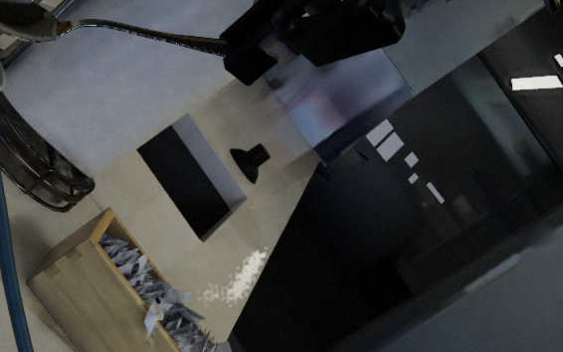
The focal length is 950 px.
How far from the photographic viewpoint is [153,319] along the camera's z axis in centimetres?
65.3

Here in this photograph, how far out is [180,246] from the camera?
111.1cm

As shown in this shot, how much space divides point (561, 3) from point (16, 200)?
1.438ft

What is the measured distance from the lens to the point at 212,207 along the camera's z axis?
1.75 metres

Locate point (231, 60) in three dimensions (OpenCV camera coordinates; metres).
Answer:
(-0.028, -0.064, 0.531)

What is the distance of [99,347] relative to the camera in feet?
2.20

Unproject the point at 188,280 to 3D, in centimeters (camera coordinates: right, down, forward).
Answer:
(-10.4, 11.7, 105.0)

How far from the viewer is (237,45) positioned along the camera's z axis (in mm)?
545

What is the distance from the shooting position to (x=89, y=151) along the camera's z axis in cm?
78.8

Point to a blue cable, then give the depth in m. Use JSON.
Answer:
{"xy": [2, 228], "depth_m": 0.476}

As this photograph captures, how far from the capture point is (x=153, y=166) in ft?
5.74

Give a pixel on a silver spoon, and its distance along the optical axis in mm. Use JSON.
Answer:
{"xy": [19, 20], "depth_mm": 516}

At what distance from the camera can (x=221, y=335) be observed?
40.63 inches
